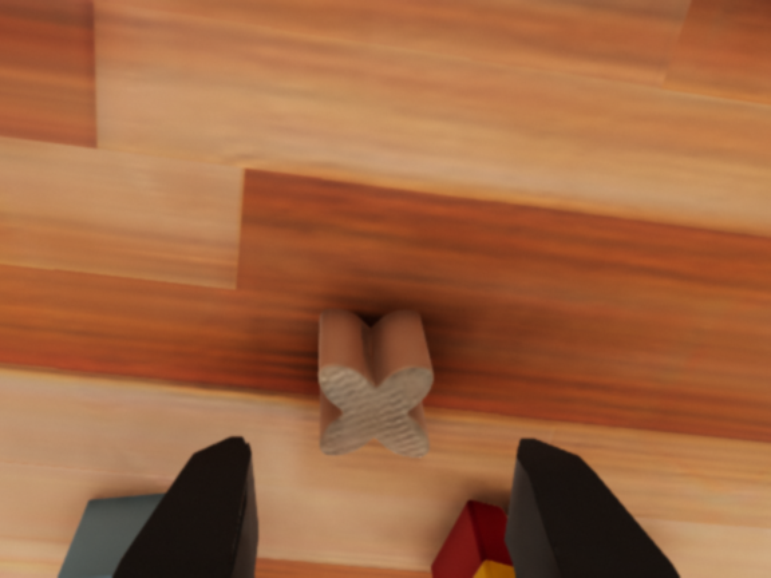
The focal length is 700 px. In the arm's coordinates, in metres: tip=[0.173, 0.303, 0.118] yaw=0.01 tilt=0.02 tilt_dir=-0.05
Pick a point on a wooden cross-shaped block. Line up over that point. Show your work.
Wooden cross-shaped block: pixel (383, 390)
Spot straight below the gripper: (377, 417)
Error right in the image ≈ 0.001 m
Error up in the image ≈ 0.007 m
Image right, in the arm's axes = (cos(yaw), sin(yaw)) = (cos(0.01), sin(0.01)) = (1.000, 0.010)
Image up, in the arm's axes = (-sin(yaw), cos(yaw)) = (-0.010, 1.000)
Move = error right × image right + error up × image up = 0.001 × (1.000, 0.010) + 0.007 × (-0.010, 1.000) = (0.001, 0.007) m
Goal = tip + move = (0.173, 0.303) + (0.001, 0.007) = (0.174, 0.310) m
Length of the move = √(0.001² + 0.007²) = 0.007 m
Lined up before moving (within 0.02 m)? 0.007 < 0.02, so yes
